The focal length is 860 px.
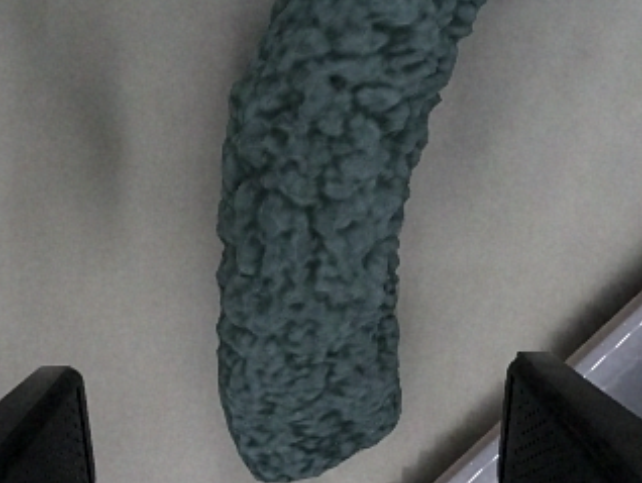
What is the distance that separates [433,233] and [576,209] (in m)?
0.028

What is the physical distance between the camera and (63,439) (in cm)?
11.0

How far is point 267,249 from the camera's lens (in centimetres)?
14.2

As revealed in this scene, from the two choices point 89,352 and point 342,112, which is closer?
point 342,112

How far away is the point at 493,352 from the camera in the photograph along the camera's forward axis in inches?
7.25

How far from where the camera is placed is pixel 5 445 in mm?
93

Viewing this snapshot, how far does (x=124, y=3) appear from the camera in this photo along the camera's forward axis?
0.493ft

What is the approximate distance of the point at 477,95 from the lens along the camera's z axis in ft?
0.524

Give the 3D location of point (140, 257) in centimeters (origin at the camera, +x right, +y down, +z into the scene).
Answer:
(-3.6, 0.3, 17.2)

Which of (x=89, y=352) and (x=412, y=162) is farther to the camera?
(x=89, y=352)

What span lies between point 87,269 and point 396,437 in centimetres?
7.8

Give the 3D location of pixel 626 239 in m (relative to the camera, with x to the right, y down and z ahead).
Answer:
(0.060, 0.000, 0.173)

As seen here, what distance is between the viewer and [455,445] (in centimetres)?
19.5

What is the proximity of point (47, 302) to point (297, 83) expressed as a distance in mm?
78

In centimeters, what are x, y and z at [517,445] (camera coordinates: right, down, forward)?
(2.6, 2.7, 11.6)

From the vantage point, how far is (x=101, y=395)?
0.187 metres

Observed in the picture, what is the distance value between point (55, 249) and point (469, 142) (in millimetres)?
84

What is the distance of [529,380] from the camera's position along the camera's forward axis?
110 mm

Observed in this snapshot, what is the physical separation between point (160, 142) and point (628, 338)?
0.097 meters

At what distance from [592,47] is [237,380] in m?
0.087
